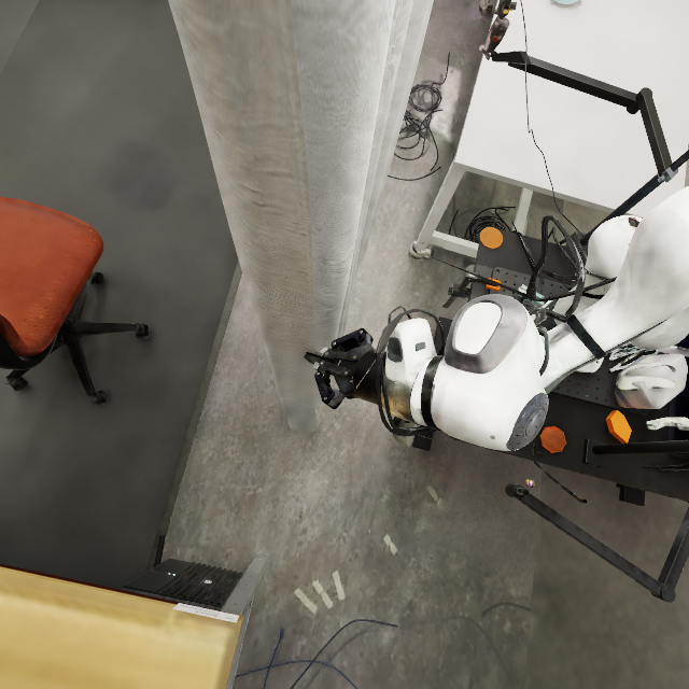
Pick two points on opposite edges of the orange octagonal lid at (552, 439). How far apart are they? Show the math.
Physical size ≈ 6.3 cm
Edge pixels: (550, 426), (555, 452)
Size in the image = √((555 − 550)² + (452 − 426)²) = 26 px
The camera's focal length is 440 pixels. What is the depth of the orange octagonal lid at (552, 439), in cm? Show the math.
Depth = focal length × physical size / size in the image = 440 × 6.3 / 26 = 106.6 cm
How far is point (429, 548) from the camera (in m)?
1.81
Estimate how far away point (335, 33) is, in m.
0.23
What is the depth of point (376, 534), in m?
1.82
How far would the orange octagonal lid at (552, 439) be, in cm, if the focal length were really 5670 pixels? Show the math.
Depth = focal length × physical size / size in the image = 5670 × 6.3 / 26 = 1373.9 cm
